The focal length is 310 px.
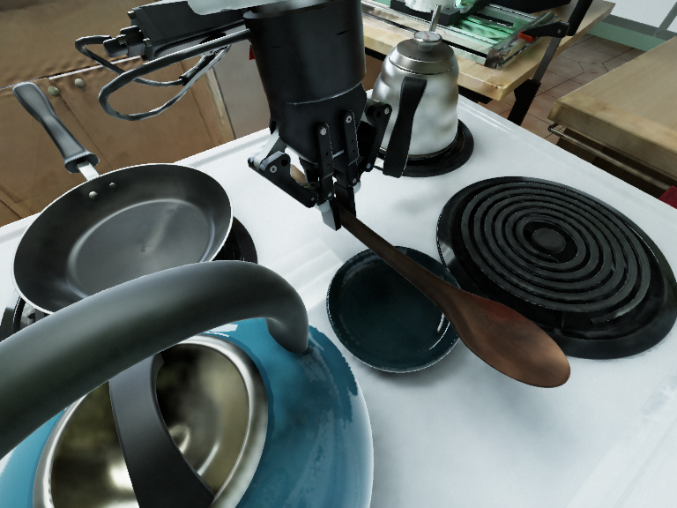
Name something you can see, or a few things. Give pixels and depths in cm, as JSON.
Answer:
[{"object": "blue kettle", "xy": [119, 330], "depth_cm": 8.8}, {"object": "black frying pan", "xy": [144, 234], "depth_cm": 35.2}, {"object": "brown wooden utensil", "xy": [520, 340], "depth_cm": 22.3}, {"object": "silver kettle", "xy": [425, 121], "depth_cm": 40.3}]

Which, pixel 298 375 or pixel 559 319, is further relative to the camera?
pixel 559 319

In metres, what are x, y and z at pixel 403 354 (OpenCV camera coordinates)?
(0.058, 0.090, 0.279)

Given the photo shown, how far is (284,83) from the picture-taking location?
195 mm

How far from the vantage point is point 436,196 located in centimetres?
40.8

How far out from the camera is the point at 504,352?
0.216m

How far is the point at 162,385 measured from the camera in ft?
0.529

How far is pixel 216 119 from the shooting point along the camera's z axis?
153.2cm

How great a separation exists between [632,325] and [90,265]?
0.544m

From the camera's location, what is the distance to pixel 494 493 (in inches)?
8.87

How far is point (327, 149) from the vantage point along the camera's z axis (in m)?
0.240

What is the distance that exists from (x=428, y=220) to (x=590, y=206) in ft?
0.651

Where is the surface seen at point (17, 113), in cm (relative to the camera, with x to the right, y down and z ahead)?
(-112.2, -49.1, 109.5)

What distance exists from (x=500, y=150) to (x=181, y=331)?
501mm

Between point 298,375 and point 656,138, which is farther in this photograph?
point 656,138

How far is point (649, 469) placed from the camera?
0.749 ft

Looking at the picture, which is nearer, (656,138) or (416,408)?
(416,408)

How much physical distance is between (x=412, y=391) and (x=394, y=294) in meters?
0.091
